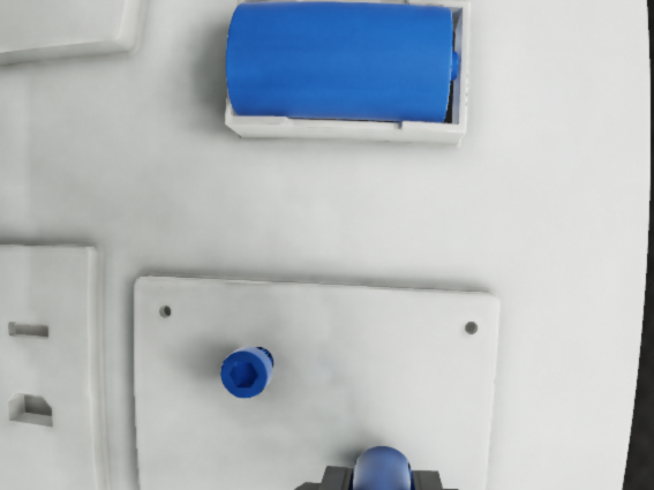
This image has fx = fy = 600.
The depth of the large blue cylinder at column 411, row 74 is 14.7 cm.
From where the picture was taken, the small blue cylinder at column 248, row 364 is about 15.9 cm away.
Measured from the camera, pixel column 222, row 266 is 18.3 cm away.
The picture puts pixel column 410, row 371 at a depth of 16.9 cm.
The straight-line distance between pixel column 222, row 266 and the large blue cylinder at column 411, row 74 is 8.1 cm.
